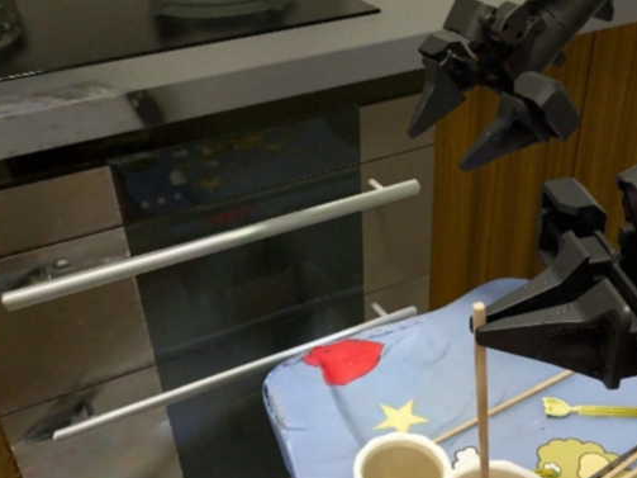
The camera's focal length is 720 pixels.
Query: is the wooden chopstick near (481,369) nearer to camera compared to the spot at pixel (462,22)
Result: yes
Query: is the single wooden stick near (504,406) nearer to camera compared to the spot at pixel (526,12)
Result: no
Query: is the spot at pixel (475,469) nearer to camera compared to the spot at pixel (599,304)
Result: no
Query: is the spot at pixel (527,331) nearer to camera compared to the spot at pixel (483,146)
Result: yes
